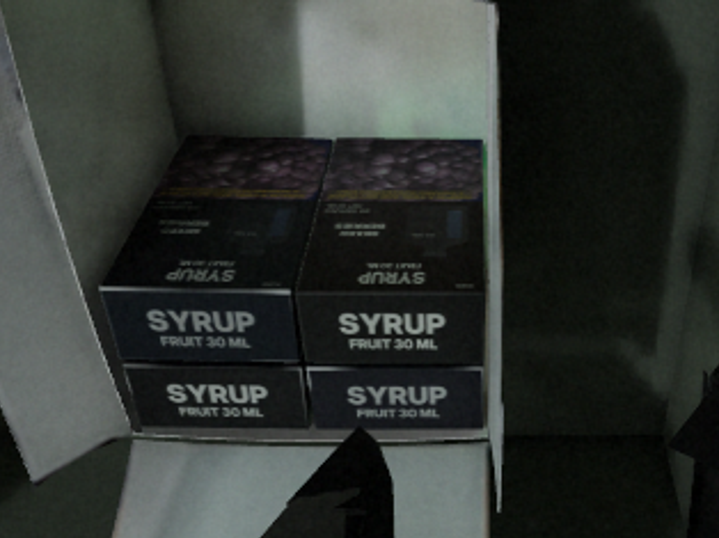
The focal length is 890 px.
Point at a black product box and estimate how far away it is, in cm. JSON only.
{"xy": [415, 296], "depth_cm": 24.3}
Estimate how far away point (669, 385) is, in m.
0.401
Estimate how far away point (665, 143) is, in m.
0.327
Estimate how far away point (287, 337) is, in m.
0.252
